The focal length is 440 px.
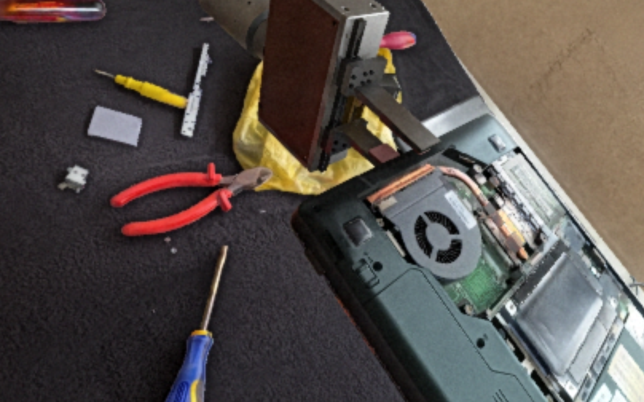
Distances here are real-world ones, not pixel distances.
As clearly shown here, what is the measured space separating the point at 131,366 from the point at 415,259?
11.20 inches

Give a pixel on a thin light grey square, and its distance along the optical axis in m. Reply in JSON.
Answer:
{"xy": [106, 118], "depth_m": 0.515}

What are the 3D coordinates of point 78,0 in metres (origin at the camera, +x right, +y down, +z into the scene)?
(-0.255, -0.224, 0.538)

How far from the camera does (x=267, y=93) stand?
40.7 centimetres

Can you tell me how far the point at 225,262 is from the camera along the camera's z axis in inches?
19.44

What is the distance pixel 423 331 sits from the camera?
0.244 m

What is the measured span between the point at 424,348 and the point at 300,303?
270 millimetres

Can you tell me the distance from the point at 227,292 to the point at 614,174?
3.353 feet

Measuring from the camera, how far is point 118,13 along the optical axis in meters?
0.583

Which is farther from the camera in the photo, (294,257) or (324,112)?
(294,257)

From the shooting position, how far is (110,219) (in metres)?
0.476

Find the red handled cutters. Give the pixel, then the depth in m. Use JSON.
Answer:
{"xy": [246, 179], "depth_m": 0.527}

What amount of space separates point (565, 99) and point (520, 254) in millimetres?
945

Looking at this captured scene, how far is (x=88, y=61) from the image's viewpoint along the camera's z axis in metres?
0.541

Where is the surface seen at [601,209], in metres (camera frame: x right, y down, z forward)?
(0.776, 0.027, 1.082)

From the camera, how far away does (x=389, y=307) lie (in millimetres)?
244

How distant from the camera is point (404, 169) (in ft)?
0.981
